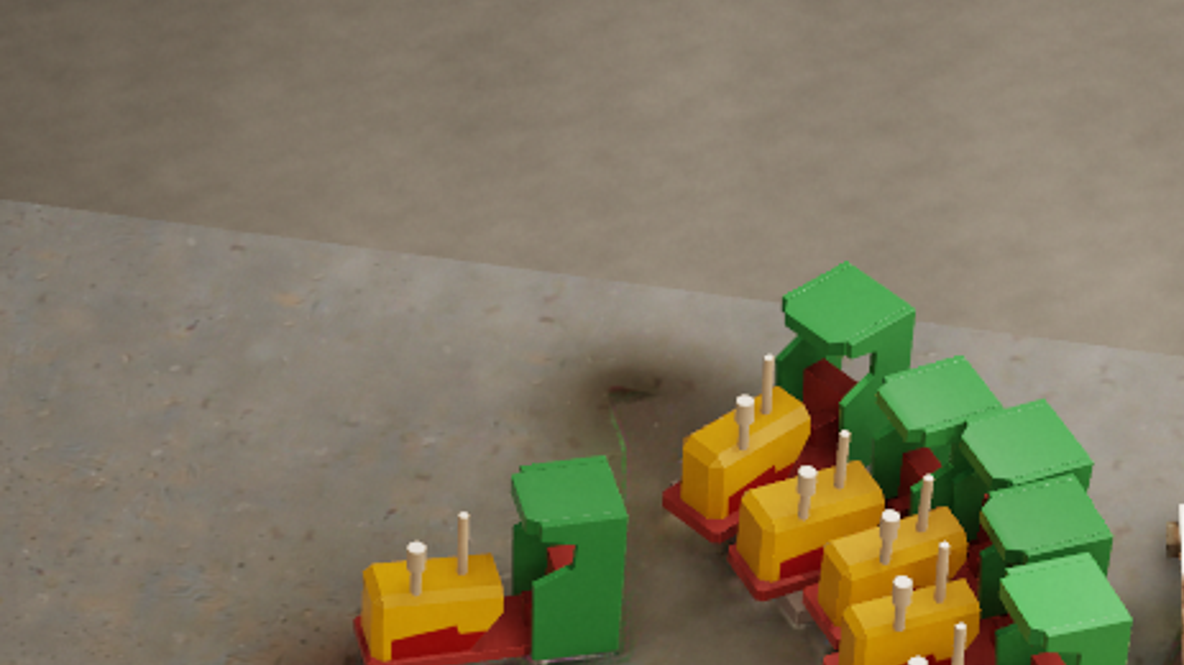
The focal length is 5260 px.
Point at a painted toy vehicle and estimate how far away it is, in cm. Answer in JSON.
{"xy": [420, 635], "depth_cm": 485.2}
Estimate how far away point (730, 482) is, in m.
4.962
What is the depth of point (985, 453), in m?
4.836
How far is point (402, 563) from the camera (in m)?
4.851
